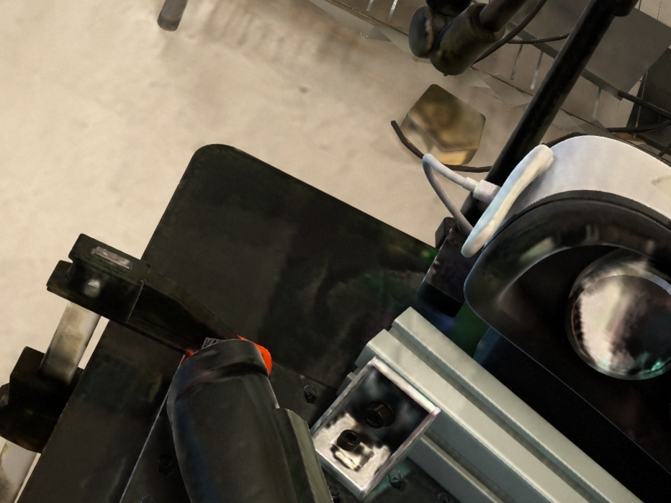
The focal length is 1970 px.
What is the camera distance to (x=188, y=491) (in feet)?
2.718

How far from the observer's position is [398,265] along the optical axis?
102.6 cm

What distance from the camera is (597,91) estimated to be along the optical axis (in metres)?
2.457

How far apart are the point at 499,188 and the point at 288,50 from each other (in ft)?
4.527

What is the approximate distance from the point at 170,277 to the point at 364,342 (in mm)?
102

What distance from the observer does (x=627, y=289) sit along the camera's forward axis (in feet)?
2.846

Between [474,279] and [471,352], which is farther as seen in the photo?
[471,352]

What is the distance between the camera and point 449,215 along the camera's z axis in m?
2.188

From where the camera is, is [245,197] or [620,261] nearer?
[620,261]

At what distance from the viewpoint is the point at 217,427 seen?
0.830 m

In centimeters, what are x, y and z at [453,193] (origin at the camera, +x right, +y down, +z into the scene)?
(13.3, -6.5, 221.6)

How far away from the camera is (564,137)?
2184 mm

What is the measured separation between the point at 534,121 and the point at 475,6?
9.9 cm

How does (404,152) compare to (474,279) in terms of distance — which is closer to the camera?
(474,279)

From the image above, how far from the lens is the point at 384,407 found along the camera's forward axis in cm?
89.9

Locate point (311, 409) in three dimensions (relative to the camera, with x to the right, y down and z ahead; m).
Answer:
(-0.011, 0.073, 0.917)

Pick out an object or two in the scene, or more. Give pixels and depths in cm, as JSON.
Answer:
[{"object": "black enabling switch", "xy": [240, 486], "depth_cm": 81.1}]

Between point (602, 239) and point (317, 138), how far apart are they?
1.350 meters
